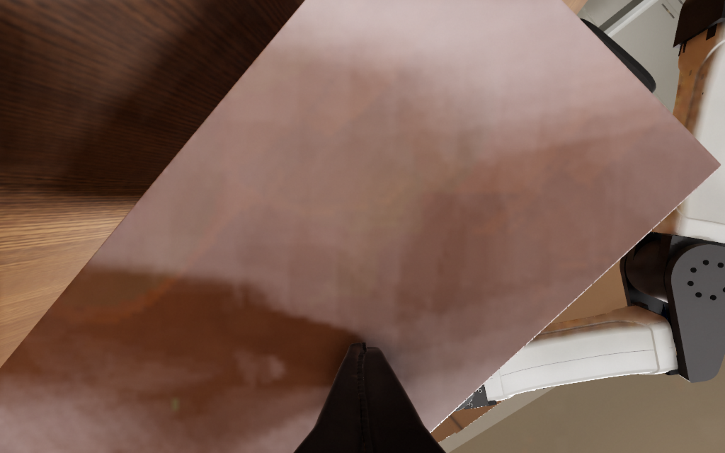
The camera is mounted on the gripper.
<question>distance camera the point at (103, 327)
No need to be exact.</question>
<answer>The camera is 0.10 meters from the point at (103, 327).</answer>
<question>distance camera the point at (316, 62)
No need to be exact.</question>
<answer>The camera is 0.09 meters from the point at (316, 62).</answer>
<question>distance camera the point at (62, 228)
No need to be exact.</question>
<answer>The camera is 0.22 meters from the point at (62, 228).</answer>
<question>distance camera the point at (27, 202)
No need to be exact.</question>
<answer>The camera is 0.18 meters from the point at (27, 202).</answer>
<question>distance camera the point at (216, 374)
No need to be exact.</question>
<answer>The camera is 0.10 meters from the point at (216, 374).</answer>
<question>distance camera the point at (69, 316)
No need to be exact.</question>
<answer>The camera is 0.10 meters from the point at (69, 316).</answer>
<question>depth of the point at (709, 272)
No need to be exact.</question>
<answer>Roughly 0.35 meters from the viewpoint.</answer>
<question>Please determine how far apart the point at (103, 327) and the point at (69, 316) are. No need to be exact.</question>
<answer>Roughly 0.01 meters.</answer>
